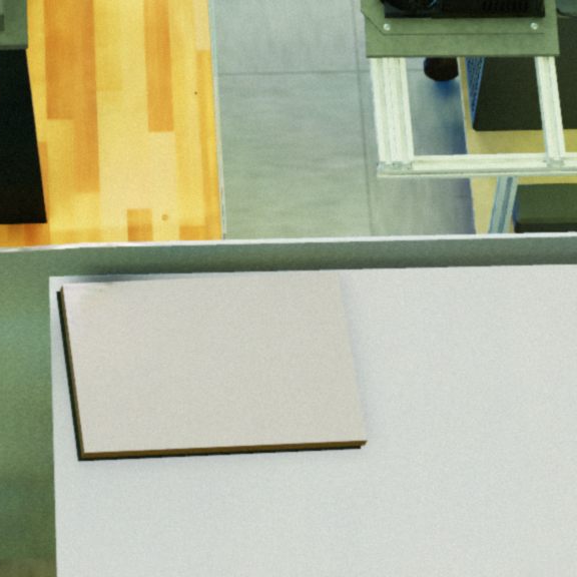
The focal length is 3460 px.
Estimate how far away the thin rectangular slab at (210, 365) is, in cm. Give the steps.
Actual size ≈ 30.7 cm
Edge pixels: (67, 372), (353, 360)
Apparent size = √((353 - 67)² + (372 - 360)²) = 286 px
Distance = focal length · actual size / apparent size = 3460 · 30.7 / 286 = 371.4 cm
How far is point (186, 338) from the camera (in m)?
3.73
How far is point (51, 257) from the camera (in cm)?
381.6
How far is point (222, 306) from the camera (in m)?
3.75
